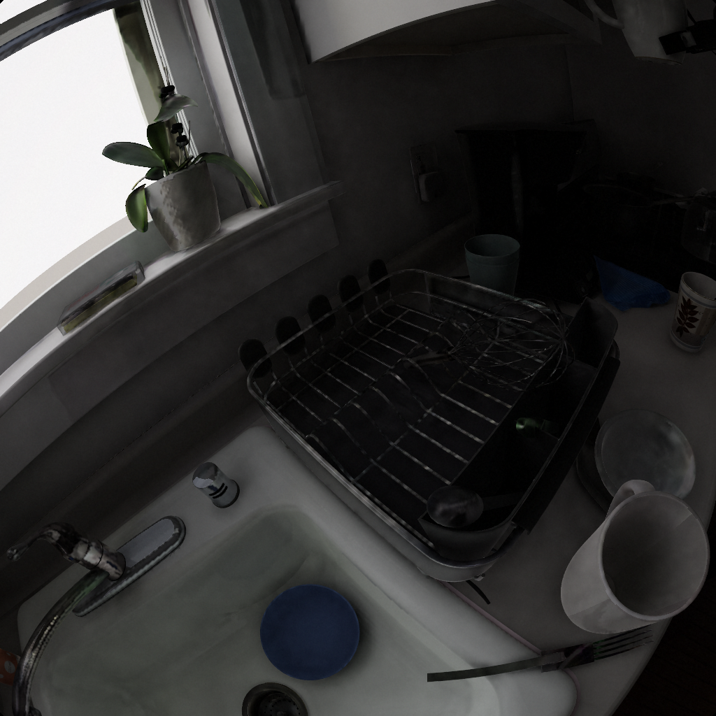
Relative to the camera, the potted orchid at x=180, y=218 sits at a depth of 36.3cm.
Point x=477, y=565 appears at a camera distance of 20.0cm.
In the depth comparison of the dish rack at x=389, y=426 and the chrome air gap cap at x=212, y=475, the closer one is the chrome air gap cap.
Along the camera's viewing axis, the blue bowl at x=314, y=618 is 43.0cm out.
The camera sees point x=662, y=223 at a depth of 80.0cm.
